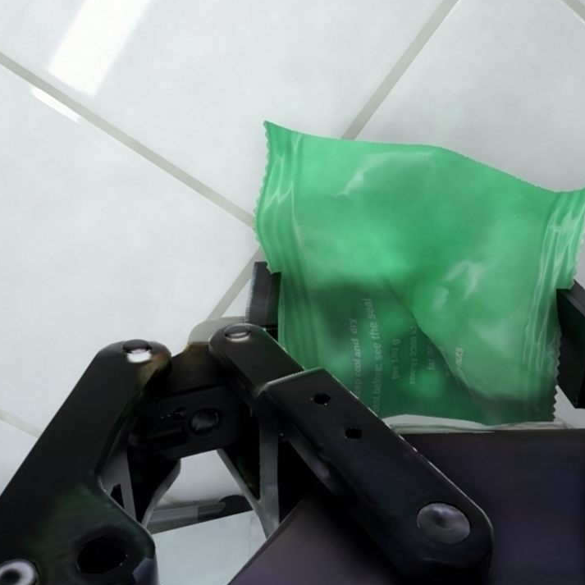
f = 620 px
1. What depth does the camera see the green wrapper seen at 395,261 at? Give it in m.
0.148 m
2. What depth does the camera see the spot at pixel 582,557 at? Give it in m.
0.077 m
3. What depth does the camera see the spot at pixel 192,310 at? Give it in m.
0.219 m
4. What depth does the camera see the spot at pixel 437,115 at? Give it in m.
0.189 m
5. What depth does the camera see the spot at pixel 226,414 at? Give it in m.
0.120 m
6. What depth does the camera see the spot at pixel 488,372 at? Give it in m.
0.151 m
